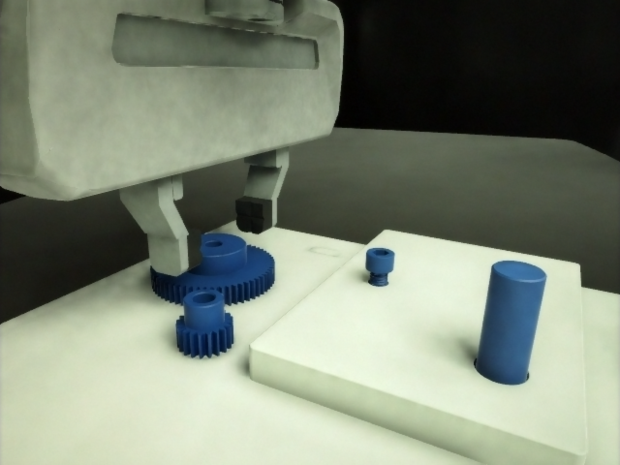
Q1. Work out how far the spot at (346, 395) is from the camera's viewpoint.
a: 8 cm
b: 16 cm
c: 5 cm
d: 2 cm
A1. b

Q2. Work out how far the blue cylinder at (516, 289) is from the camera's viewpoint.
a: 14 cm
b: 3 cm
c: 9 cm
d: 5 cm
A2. a

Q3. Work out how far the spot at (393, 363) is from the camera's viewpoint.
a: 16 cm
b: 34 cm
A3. a

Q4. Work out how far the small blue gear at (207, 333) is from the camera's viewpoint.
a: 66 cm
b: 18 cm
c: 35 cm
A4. b

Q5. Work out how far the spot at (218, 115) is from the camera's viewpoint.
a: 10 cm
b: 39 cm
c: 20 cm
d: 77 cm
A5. c

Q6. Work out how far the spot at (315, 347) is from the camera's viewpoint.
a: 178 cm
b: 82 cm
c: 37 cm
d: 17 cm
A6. d

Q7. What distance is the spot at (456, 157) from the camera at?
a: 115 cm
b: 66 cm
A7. b

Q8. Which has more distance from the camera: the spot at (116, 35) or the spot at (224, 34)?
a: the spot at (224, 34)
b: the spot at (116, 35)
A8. a

